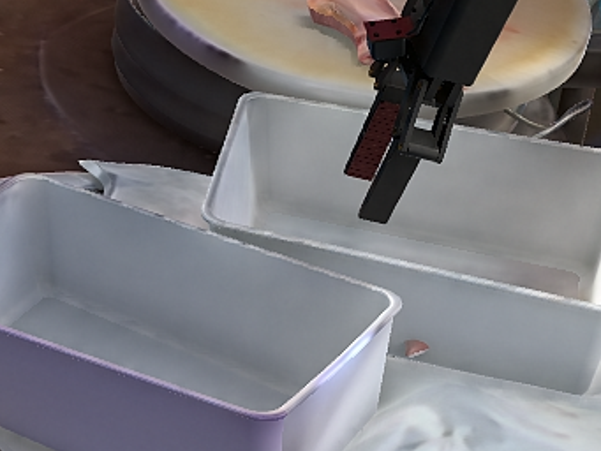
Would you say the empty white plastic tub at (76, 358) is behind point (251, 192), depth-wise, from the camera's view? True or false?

False

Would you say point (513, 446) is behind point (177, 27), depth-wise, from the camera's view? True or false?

False

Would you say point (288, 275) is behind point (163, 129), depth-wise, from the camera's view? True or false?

False

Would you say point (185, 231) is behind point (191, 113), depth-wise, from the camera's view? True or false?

False

